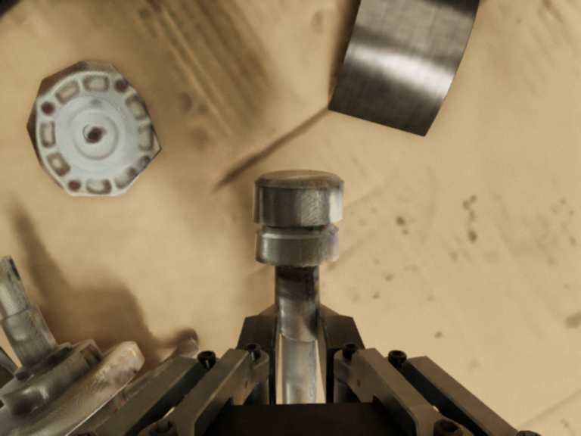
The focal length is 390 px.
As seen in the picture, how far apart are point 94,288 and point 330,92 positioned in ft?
0.661

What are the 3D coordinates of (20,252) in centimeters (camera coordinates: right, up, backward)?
(-17.9, -2.3, -25.7)

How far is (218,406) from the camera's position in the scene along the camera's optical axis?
0.086 m

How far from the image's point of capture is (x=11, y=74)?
24.2 cm

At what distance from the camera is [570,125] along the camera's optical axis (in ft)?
0.801

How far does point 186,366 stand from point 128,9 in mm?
228

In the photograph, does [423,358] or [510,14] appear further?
[510,14]

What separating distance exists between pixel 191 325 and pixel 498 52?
0.264 meters

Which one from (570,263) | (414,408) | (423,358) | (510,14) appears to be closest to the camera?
(414,408)

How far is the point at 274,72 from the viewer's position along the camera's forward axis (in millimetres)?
241

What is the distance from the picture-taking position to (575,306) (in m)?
0.260

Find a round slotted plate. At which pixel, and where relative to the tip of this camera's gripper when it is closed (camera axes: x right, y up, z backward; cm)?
(88, 154), offset (-13.0, 8.2, -6.0)

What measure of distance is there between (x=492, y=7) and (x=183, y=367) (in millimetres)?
262

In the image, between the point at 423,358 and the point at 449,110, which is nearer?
the point at 423,358

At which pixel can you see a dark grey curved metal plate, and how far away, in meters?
(397,89), 0.226 meters

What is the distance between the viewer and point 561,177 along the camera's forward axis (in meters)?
0.249

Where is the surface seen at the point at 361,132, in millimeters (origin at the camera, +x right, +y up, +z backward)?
(45, 54, -246)

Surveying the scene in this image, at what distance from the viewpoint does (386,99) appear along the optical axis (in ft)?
0.757

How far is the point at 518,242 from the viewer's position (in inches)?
10.02

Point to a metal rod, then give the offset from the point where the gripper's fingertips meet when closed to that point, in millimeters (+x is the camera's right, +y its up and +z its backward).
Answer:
[288, 196], offset (-4, 51, 39)
